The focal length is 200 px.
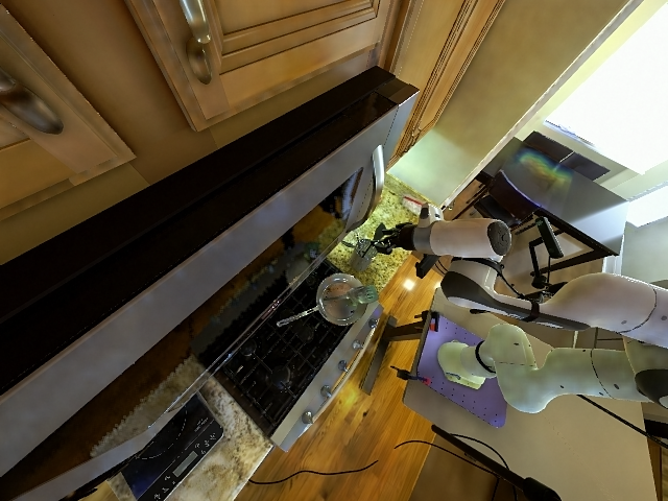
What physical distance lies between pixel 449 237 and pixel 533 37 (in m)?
0.851

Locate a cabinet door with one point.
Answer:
(481,23)

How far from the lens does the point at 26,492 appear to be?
0.197 meters

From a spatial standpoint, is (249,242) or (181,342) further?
(181,342)

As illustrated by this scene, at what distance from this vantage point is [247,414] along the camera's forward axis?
0.845 m

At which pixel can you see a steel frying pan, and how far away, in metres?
(341, 311), 1.051 metres

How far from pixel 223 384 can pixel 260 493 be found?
1180 mm

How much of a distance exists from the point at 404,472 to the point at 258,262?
214.3 centimetres

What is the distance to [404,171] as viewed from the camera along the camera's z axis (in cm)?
135.0

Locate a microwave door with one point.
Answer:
(104, 388)

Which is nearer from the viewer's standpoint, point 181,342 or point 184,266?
point 184,266

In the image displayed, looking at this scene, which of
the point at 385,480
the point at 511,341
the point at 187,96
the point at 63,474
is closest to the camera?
the point at 187,96

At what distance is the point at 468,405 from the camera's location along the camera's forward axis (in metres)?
0.902

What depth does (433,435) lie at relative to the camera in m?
1.628

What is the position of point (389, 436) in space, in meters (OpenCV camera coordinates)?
(0.439, 1.464, 1.592)

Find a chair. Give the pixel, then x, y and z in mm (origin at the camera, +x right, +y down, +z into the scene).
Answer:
(505, 200), at (1600, -462, 1889)

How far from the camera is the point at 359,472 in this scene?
148.2 centimetres

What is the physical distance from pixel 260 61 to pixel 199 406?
109.5 cm

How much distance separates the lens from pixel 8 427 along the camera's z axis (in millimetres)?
139

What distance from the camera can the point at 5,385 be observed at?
0.423ft

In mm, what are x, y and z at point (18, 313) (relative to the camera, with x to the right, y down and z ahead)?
(-227, 45, 146)
